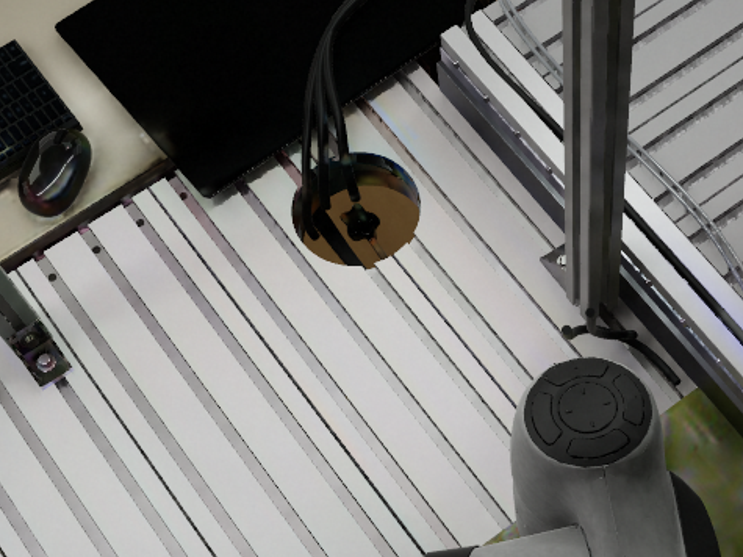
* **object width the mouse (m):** 0.05
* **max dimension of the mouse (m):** 0.08
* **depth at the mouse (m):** 1.27
